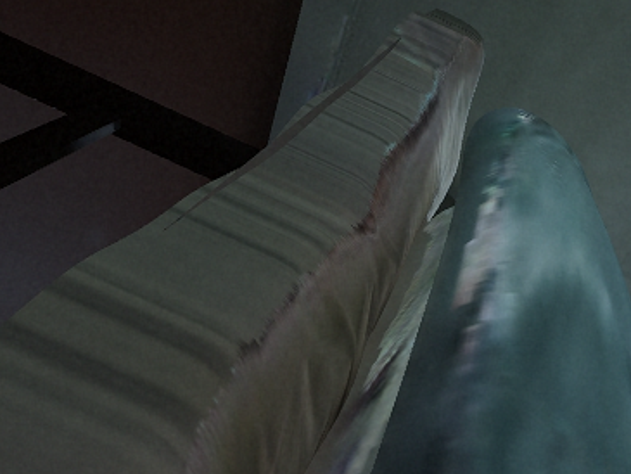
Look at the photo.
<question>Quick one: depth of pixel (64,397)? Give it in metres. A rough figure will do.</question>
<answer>Approximately 0.14 meters.</answer>
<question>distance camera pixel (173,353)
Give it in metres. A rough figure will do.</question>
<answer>About 0.16 meters.</answer>
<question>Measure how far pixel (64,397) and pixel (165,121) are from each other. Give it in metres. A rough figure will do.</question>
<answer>Just about 0.48 meters.</answer>
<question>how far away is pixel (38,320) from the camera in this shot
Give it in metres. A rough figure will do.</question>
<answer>The camera is 0.16 meters from pixel (38,320).</answer>
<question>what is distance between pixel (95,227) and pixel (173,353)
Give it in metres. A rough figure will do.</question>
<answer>They're about 0.85 meters apart.</answer>
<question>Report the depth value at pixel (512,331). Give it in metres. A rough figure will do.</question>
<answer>Approximately 0.10 meters.</answer>
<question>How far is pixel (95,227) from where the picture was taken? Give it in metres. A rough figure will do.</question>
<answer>Roughly 0.97 meters.</answer>
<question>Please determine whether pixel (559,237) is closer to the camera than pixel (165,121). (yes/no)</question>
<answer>yes</answer>
